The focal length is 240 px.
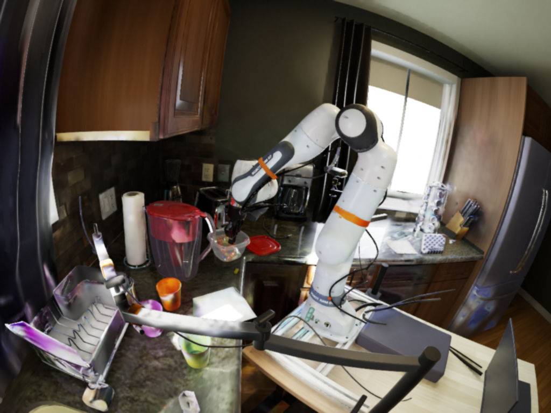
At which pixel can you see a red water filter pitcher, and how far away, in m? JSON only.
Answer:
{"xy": [181, 259], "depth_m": 0.762}

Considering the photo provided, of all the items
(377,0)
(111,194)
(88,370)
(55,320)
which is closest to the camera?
(88,370)

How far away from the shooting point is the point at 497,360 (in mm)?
446

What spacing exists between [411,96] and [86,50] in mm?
2019

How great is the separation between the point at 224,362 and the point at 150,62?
0.789 meters

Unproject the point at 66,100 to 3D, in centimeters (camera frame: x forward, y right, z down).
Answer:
(47.7, -61.5, -31.2)

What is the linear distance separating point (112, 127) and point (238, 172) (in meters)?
0.447

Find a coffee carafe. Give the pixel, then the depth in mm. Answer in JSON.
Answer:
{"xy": [297, 192], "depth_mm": 1408}

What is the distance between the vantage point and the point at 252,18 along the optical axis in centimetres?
120.5

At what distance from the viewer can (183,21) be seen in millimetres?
485

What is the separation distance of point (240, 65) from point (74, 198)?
3.896 feet

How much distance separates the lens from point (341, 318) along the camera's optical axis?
71.4 centimetres

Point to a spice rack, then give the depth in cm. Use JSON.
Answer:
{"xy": [431, 225], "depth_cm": 146.5}

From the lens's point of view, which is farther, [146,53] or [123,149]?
[123,149]

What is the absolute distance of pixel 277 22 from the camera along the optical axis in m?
1.228

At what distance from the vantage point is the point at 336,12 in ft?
3.987

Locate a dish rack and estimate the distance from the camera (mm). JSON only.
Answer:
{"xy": [92, 373], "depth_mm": 320}

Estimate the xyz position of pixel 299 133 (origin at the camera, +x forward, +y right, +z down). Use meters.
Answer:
(0.665, 0.068, -0.209)

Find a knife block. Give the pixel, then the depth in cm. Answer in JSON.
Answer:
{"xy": [451, 228], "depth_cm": 147.2}

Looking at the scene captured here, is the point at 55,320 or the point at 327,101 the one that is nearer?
the point at 55,320

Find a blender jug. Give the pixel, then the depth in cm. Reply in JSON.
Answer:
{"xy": [174, 170], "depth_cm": 133.7}

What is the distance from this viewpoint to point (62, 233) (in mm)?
584

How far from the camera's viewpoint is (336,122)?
558 mm
